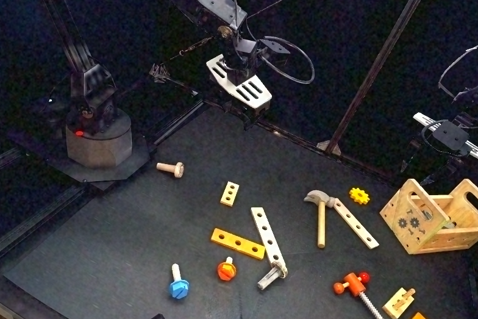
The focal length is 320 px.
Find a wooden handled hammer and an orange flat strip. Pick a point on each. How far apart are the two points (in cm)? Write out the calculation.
Wooden handled hammer: at (316, 197), depth ≈ 78.7 cm
Orange flat strip: at (246, 244), depth ≈ 64.3 cm
Offset in the image plane ≈ 19.8 cm
Depth offset = 78.7 - 64.3 = 14.4 cm
Straight-line distance = sqrt(offset in the image plane^2 + depth offset^2) = sqrt(19.8^2 + 14.4^2) = 24.5 cm
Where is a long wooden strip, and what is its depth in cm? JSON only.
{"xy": [271, 252], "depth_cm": 64.5}
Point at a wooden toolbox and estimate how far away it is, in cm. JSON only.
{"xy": [467, 215], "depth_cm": 81.5}
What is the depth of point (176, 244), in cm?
61.0
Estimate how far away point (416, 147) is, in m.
0.628
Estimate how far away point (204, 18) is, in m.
0.474
